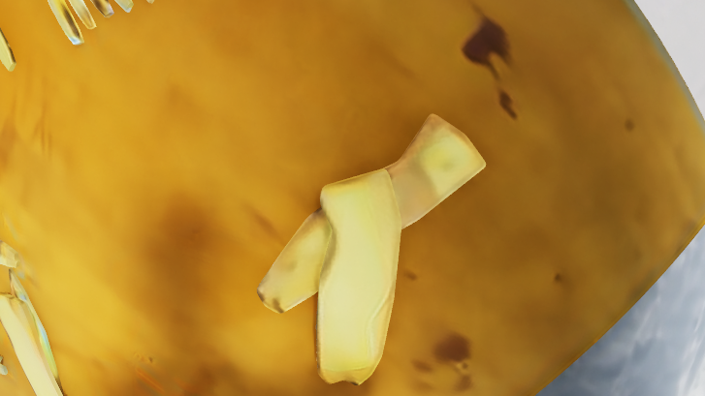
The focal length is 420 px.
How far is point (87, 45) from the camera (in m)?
0.102
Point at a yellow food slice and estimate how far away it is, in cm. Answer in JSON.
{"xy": [373, 228], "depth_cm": 11.7}
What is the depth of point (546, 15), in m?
0.101
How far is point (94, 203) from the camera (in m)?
0.120
